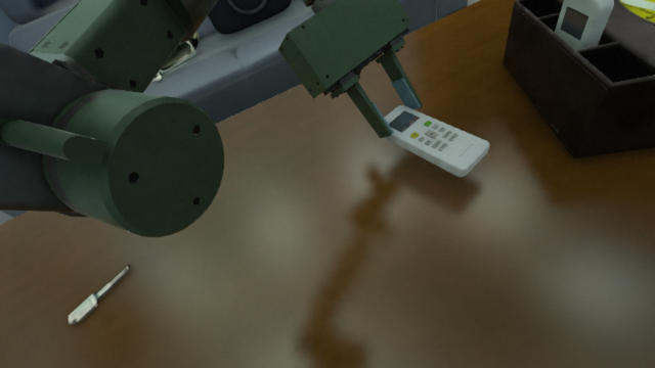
Prompt: Estimate the camera's range to the point at column 550, row 281.
Response: 26 cm

Prompt: Estimate the camera's range to the white remote control at pixel column 441, row 148.
Response: 34 cm

Prompt: Estimate the camera's range to the yellow tissue pack at pixel column 651, row 14.
Response: 32 cm

